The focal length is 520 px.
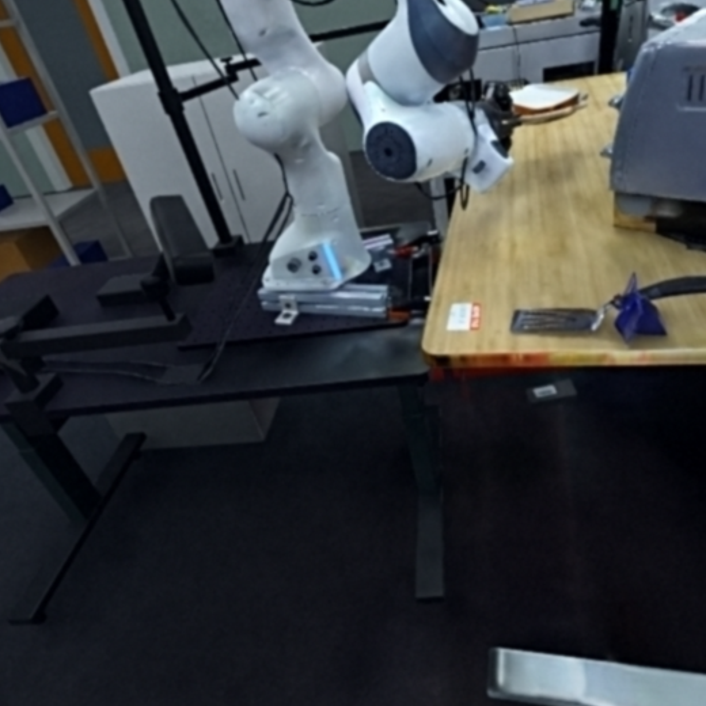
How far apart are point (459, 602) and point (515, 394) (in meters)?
0.70

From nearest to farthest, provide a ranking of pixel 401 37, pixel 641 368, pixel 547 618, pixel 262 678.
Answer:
pixel 401 37 < pixel 547 618 < pixel 262 678 < pixel 641 368

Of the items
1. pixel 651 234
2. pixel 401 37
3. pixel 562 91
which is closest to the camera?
pixel 401 37

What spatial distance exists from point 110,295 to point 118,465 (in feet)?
2.53

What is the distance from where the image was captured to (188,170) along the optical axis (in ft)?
7.47

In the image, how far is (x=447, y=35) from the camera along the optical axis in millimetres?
505

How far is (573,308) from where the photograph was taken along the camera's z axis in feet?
1.83

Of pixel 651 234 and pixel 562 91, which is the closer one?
pixel 651 234

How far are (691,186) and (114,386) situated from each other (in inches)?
38.77

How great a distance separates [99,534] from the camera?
177.2cm

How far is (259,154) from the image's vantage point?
2.17 metres

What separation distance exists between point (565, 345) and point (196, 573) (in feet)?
4.44

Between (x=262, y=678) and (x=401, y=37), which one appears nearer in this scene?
(x=401, y=37)

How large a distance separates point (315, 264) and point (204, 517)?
1.02 m

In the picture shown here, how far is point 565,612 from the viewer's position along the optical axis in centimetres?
125.1

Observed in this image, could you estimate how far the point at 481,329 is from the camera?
1.916ft

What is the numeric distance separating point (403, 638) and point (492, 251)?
985 mm

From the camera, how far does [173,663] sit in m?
1.42

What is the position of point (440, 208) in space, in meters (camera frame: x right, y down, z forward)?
(0.391, -0.645, 2.156)

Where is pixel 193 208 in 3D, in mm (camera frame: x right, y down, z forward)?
(-700, -686, 2394)

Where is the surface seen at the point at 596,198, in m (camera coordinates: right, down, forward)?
(0.389, -0.249, 0.759)

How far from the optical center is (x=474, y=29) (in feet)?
1.70

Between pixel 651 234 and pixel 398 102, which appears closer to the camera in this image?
pixel 398 102
